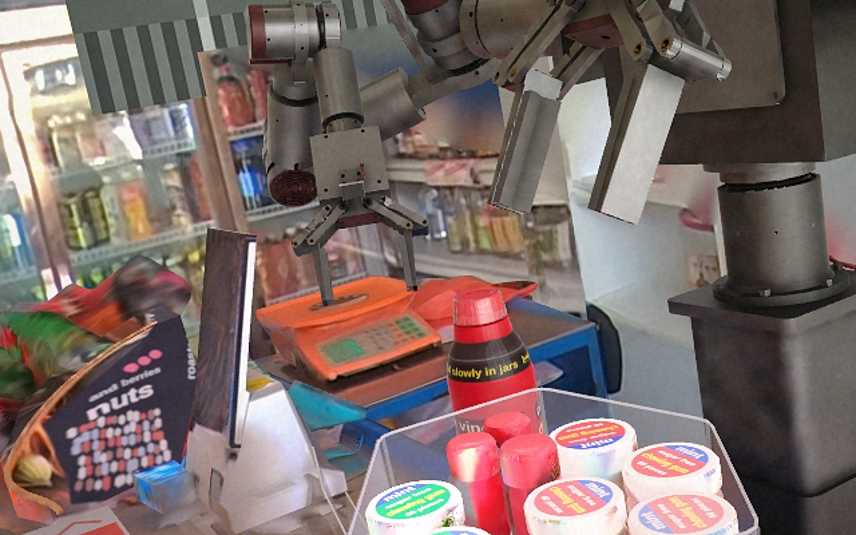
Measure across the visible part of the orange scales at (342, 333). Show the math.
Actual size ≈ 28.5 cm
Edge pixels: (281, 355), (413, 309)
Apparent size = √((413 - 281)² + (355 - 309)²) = 140 px
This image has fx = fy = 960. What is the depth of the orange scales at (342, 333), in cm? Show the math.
Distance = focal length × actual size / apparent size = 960 × 28.5 / 140 = 195.4 cm
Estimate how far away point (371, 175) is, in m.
1.094
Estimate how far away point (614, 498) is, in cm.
48.7
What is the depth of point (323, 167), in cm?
109.8
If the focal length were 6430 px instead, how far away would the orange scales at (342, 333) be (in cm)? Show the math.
Distance = focal length × actual size / apparent size = 6430 × 28.5 / 140 = 1309.0 cm
